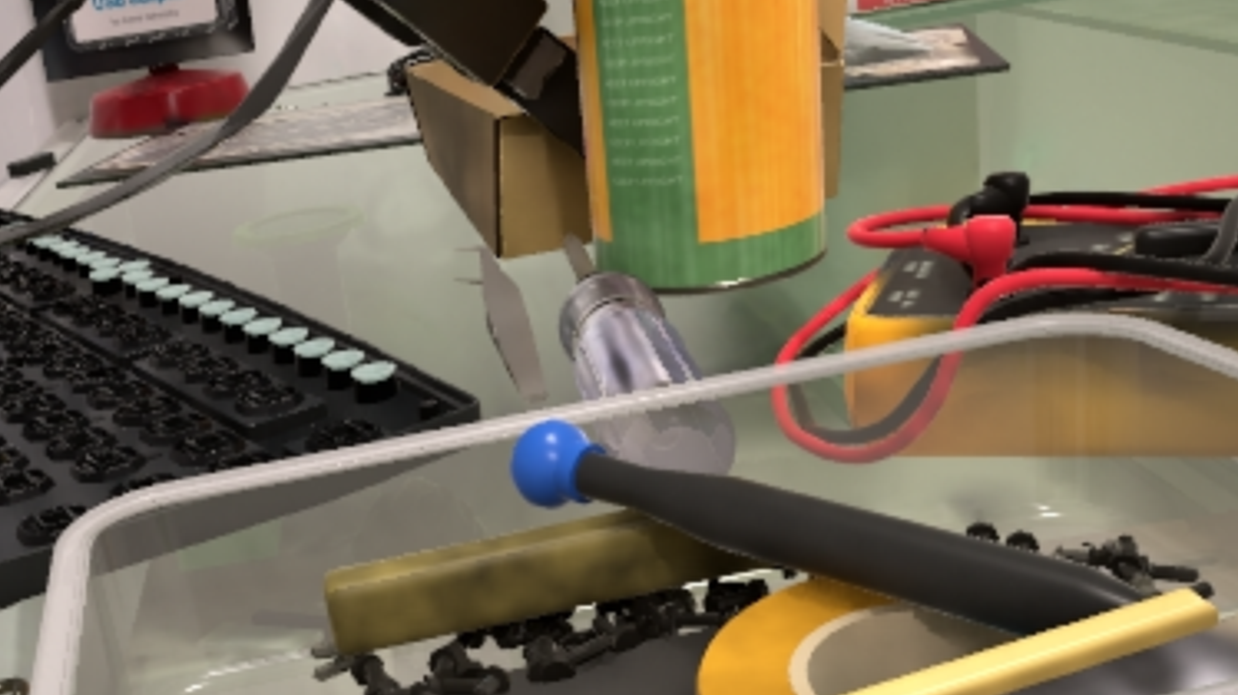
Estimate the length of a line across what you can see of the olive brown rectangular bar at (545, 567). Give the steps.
Actual size ≈ 1.3 cm
Edge pixels: (537, 526), (555, 611)
Size in pixels = √((555 − 537)² + (611 − 526)²) = 87 px
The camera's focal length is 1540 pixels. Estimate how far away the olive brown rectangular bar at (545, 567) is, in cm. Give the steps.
Distance = focal length × actual size ÷ size in pixels = 1540 × 1.3 ÷ 87 = 23.0 cm
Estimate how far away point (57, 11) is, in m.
0.504
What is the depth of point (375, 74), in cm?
101.7
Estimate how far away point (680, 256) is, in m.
0.402
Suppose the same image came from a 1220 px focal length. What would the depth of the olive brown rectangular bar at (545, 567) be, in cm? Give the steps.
Distance = focal length × actual size ÷ size in pixels = 1220 × 1.3 ÷ 87 = 18.2 cm
